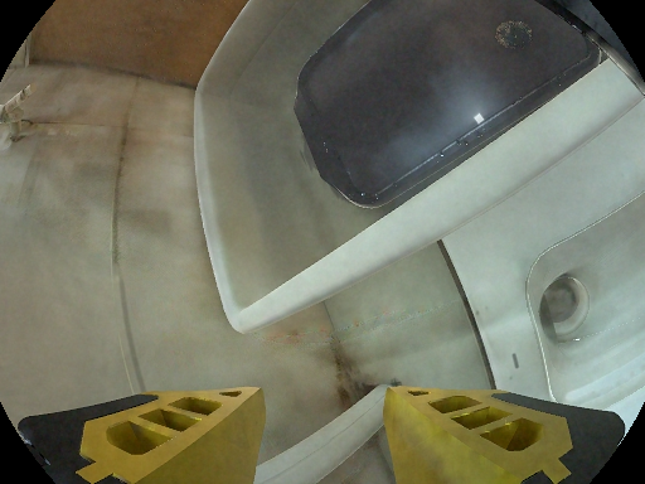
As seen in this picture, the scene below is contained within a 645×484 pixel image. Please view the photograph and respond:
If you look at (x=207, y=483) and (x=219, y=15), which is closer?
(x=207, y=483)

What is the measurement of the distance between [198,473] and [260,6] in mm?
483

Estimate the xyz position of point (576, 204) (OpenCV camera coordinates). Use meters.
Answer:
(0.250, -0.037, 0.150)

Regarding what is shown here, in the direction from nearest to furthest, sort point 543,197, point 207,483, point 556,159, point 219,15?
point 207,483
point 556,159
point 543,197
point 219,15

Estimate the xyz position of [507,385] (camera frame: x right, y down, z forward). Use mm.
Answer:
(213, 165, 197)

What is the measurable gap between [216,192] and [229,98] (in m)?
0.234

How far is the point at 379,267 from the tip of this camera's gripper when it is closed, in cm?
7.5

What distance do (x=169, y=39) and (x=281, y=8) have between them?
210mm

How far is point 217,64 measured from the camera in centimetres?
33.8

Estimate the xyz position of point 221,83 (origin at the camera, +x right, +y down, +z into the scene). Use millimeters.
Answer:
(-192, -300, 377)

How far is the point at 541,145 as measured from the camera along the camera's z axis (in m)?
0.065

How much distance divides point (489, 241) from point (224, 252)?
0.293 metres

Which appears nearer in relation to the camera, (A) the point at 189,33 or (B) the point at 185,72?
(A) the point at 189,33

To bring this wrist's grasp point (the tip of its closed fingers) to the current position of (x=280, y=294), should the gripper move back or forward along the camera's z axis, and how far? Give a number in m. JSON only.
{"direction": "forward", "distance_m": 0.110}

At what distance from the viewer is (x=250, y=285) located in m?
0.271

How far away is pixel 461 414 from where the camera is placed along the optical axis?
0.038m

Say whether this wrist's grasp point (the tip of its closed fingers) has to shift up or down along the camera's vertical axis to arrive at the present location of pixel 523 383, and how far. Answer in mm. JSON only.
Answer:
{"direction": "down", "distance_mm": 107}

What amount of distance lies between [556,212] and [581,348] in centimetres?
24.2

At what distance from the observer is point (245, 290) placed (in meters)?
0.264

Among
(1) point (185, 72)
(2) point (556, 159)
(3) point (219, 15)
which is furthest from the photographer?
(1) point (185, 72)

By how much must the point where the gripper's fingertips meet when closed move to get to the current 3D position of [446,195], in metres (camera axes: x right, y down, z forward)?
(0.053, -0.074, 0.026)

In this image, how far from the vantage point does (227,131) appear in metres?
0.362

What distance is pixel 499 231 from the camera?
0.212 meters

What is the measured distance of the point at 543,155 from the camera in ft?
0.216

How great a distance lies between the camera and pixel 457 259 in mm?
246

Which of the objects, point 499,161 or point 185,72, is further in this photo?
point 185,72

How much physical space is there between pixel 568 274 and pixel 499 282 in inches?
6.66
